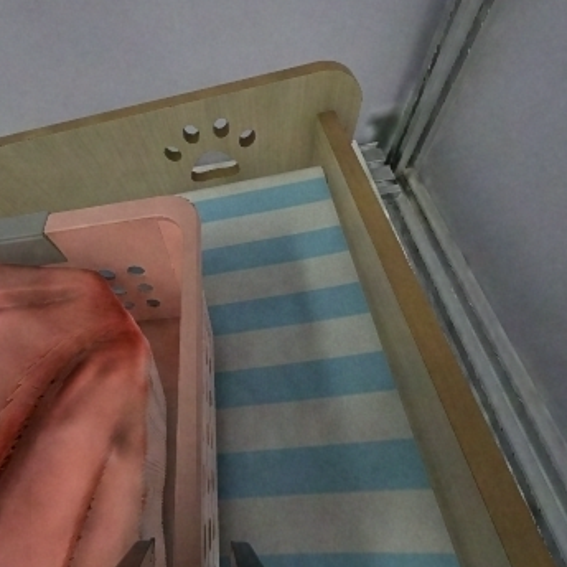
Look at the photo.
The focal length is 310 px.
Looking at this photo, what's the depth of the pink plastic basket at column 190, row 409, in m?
The camera is 0.076 m from the pink plastic basket at column 190, row 409.
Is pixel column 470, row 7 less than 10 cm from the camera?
No.
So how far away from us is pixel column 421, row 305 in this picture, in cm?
That's 15.3 cm.
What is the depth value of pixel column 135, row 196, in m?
0.234 m from the camera.
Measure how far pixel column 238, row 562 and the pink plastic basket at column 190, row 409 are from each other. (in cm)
My estimate is 4.0 cm.
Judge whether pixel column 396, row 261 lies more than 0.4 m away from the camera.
No.
